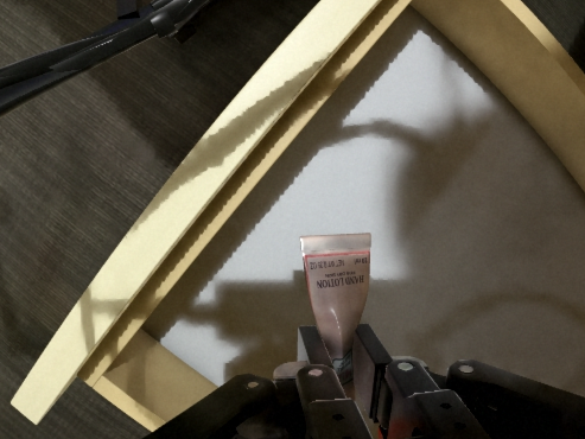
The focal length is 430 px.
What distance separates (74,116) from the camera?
787 mm

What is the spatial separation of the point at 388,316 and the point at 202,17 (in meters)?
0.722

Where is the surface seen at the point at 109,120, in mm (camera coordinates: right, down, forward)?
(-364, -200, 795)

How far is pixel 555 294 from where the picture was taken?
0.316 metres

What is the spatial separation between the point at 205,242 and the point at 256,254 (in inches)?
3.41

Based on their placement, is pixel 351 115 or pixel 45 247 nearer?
pixel 351 115

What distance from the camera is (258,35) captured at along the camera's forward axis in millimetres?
801

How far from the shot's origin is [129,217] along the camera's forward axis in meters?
0.820

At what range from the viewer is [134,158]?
80.8 cm

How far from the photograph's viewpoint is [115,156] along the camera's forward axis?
0.804 m

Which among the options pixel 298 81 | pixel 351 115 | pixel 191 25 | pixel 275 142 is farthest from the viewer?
pixel 191 25

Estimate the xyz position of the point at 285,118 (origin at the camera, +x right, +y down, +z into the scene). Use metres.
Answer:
(-0.003, -0.049, 0.204)

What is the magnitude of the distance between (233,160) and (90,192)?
73.9 centimetres

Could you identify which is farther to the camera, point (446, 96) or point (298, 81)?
point (446, 96)

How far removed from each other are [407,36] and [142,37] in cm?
24.7

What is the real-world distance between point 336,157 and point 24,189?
784 millimetres

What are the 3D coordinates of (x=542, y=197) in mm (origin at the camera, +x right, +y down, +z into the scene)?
(200, -17, 305)

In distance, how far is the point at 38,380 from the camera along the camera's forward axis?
0.182 m

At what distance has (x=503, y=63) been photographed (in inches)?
10.17

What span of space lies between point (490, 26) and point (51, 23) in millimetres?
880

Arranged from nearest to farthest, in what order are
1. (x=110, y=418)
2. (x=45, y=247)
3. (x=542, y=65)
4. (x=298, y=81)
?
1. (x=298, y=81)
2. (x=542, y=65)
3. (x=45, y=247)
4. (x=110, y=418)

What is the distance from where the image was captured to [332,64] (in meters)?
0.202

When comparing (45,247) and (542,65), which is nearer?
(542,65)
